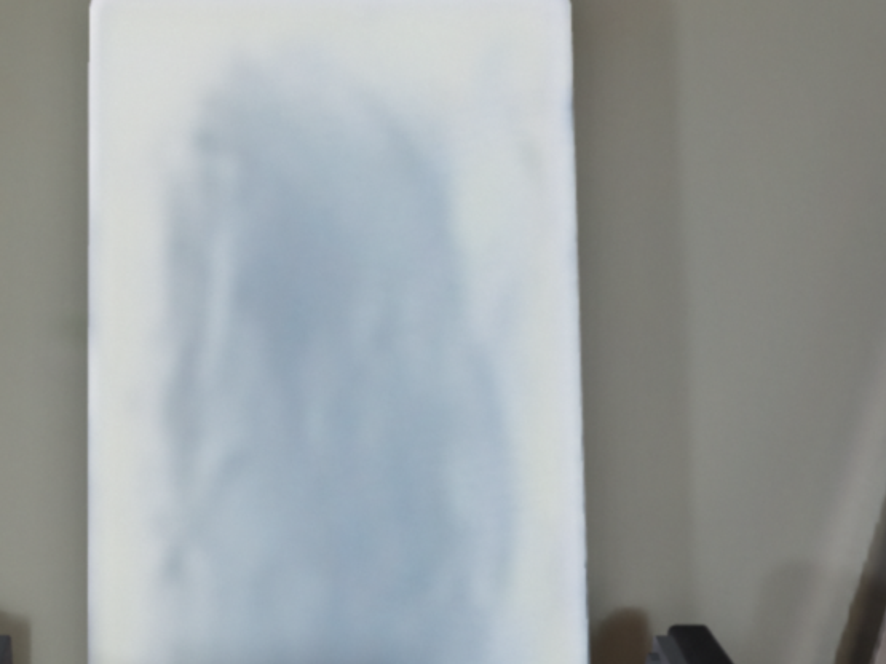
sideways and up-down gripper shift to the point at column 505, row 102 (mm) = right 22 and up 68
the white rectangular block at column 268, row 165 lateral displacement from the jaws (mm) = left 7
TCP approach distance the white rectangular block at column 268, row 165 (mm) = 9
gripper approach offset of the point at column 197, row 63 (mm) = 14
